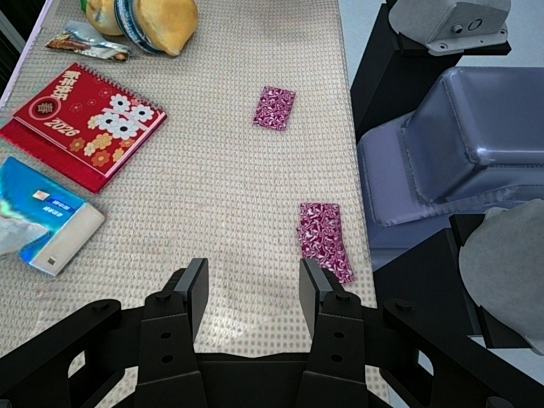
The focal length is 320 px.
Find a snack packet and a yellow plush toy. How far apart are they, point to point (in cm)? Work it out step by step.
Snack packet: at (90, 41), depth ~ 58.7 cm
Yellow plush toy: at (143, 7), depth ~ 51.1 cm
Gap across the image ~ 12.9 cm
Depth gap = 58.7 - 51.1 = 7.6 cm
Distance = sqrt(gap across the image**2 + depth gap**2) = sqrt(12.9**2 + 7.6**2) = 15.0 cm
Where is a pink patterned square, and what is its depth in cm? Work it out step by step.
Pixel: (278, 99)
Edge pixels: (258, 103), (290, 112)
Apparent span = sqrt((290 - 258)**2 + (112 - 103)**2) = 33 px
Physical span ~ 5.7 cm
Depth = focal length * physical span / apparent span = 320 * 5.7 / 33 = 55.3 cm
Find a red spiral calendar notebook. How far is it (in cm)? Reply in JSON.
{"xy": [103, 137], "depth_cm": 49.4}
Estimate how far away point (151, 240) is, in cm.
43.6
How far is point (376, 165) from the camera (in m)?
0.72
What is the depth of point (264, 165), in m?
0.49
